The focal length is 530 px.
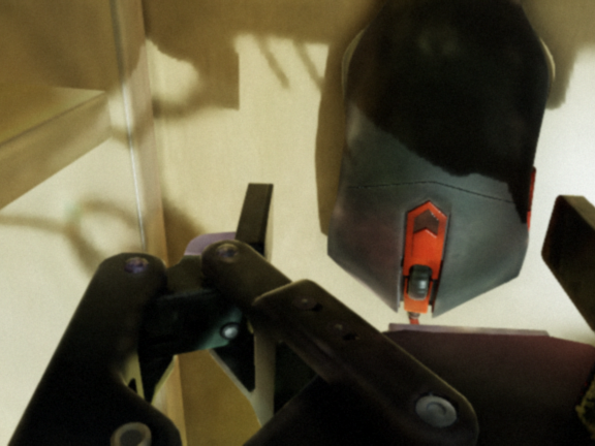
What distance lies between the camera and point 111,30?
17.9cm

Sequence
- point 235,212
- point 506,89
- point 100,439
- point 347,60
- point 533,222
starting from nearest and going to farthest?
1. point 100,439
2. point 506,89
3. point 347,60
4. point 533,222
5. point 235,212

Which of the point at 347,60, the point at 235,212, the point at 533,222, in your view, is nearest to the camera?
the point at 347,60

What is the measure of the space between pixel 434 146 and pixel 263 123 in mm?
73

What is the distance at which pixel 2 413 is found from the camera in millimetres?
297

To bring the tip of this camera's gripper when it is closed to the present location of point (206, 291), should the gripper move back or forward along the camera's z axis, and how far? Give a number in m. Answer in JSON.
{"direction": "back", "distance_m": 0.058}

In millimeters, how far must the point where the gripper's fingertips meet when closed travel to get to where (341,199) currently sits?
22

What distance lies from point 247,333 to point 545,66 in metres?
0.118

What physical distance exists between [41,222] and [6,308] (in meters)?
0.060

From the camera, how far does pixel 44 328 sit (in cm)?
25.6

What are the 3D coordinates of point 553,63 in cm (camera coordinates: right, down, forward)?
(8.0, -5.0, 16.9)

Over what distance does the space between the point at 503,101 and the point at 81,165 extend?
0.154 meters

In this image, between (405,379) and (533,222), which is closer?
(405,379)

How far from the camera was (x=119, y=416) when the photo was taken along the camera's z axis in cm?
7.6

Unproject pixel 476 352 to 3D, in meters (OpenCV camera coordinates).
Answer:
(0.031, 0.023, 0.094)

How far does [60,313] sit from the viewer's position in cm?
24.9

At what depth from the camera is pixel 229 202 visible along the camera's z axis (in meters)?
0.223

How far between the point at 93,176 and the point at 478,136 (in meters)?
0.143

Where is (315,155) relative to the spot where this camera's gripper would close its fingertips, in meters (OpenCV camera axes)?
(-0.027, -0.019, 0.035)

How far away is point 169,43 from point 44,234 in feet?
0.326

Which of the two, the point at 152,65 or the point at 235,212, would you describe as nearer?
the point at 152,65

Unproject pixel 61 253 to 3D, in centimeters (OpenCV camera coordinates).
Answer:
(-10.3, 1.3, 23.1)

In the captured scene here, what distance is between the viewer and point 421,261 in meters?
0.181

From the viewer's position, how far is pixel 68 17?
17.9 cm

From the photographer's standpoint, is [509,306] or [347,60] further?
[509,306]

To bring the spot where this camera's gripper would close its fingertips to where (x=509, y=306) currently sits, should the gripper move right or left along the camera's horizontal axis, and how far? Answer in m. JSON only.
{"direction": "right", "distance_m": 0.052}

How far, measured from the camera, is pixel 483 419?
0.264 feet
